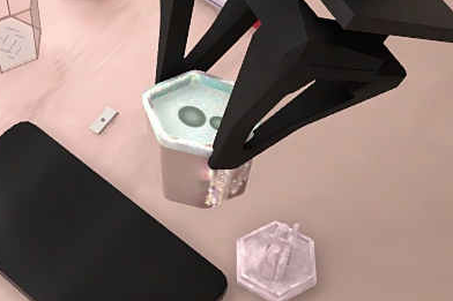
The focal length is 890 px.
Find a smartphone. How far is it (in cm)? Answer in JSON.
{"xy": [38, 182], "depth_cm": 45.6}
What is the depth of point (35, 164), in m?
0.462
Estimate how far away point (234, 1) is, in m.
0.363
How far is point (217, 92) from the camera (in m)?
0.365
